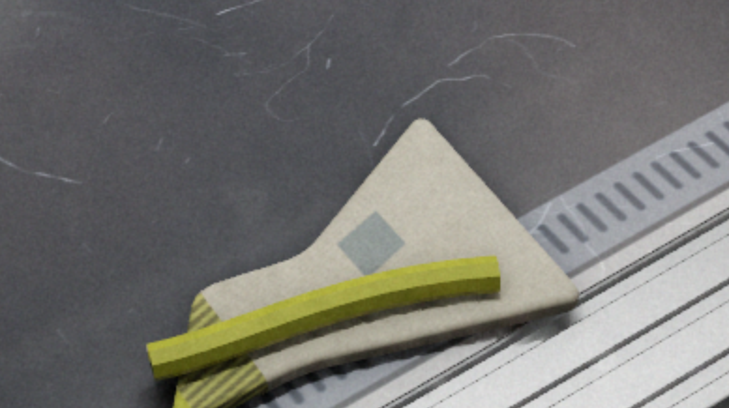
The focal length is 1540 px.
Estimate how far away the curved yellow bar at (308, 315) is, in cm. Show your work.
True size: about 16.9 cm
Endpoints: (148, 358), (498, 266)
Size in pixels = sqrt((498 - 148)^2 + (358 - 266)^2) = 362 px
Depth = focal length * true size / size in pixels = 1540 * 16.9 / 362 = 71.9 cm
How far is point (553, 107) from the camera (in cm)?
81.3
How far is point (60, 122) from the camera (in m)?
0.84
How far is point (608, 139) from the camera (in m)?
0.80
